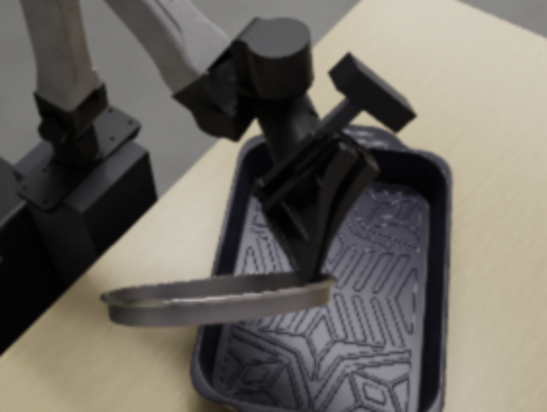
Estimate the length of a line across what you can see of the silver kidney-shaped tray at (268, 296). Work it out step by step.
True size ≈ 17.5 cm
Opposite edges: (108, 312), (331, 287)
Size in pixels = √((331 − 108)² + (312 − 287)²) = 224 px
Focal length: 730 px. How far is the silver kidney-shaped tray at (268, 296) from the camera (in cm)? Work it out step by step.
Depth = focal length × true size ÷ size in pixels = 730 × 17.5 ÷ 224 = 57.0 cm
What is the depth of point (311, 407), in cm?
85.0
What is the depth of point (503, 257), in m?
0.948
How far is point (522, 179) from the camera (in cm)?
101.2
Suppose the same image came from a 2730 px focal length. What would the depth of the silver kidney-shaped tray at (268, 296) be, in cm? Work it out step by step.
Depth = focal length × true size ÷ size in pixels = 2730 × 17.5 ÷ 224 = 213.3 cm
